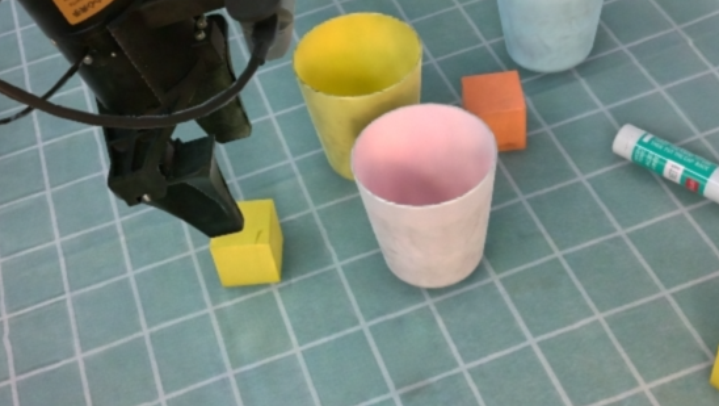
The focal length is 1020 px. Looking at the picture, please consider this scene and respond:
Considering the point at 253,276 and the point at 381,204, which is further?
the point at 253,276

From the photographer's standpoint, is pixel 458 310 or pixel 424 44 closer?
pixel 458 310

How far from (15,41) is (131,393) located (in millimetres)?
354

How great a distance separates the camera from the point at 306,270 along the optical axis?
596mm

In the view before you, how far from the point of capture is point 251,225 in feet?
1.892

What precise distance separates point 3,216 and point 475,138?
315 millimetres

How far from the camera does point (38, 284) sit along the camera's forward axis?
24.16 inches

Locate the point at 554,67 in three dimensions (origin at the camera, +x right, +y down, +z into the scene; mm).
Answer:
(127, -88, 672)

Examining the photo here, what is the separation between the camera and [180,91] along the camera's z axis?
1.550ft

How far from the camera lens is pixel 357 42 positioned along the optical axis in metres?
0.628

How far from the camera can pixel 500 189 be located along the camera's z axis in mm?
618

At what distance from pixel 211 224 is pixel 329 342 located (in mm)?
95

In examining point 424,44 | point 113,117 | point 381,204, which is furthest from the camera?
point 424,44

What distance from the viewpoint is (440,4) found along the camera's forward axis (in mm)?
745

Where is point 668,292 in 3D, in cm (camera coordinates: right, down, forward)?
(16.6, 4.8, 55.5)

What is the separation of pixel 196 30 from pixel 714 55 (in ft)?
1.189

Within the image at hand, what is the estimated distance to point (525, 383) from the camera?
52.8cm

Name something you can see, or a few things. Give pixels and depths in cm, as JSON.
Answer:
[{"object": "pink cup", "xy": [408, 172], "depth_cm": 58.5}]
